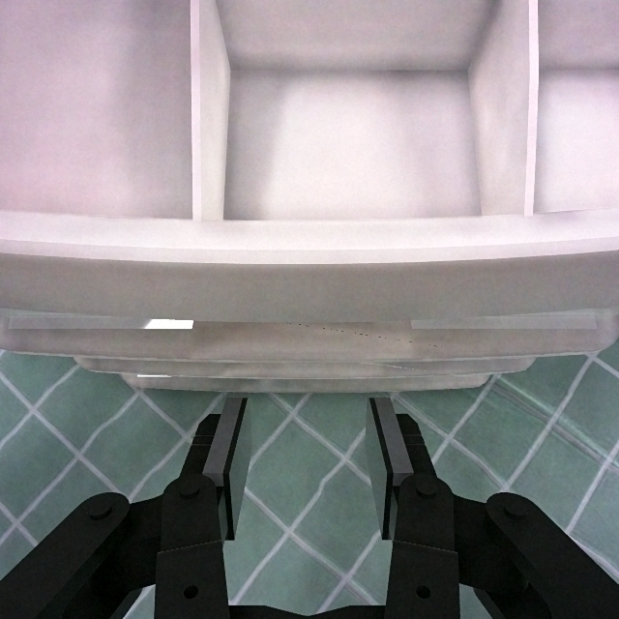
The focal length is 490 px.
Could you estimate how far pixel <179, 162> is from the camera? 0.110 m
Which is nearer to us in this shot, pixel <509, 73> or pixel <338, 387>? Pixel <509, 73>
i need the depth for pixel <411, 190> 0.108 m
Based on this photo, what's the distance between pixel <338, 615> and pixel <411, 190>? 0.085 m
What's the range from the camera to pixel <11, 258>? 0.087 m
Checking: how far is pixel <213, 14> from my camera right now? 0.096 m
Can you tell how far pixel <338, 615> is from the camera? 0.087 m
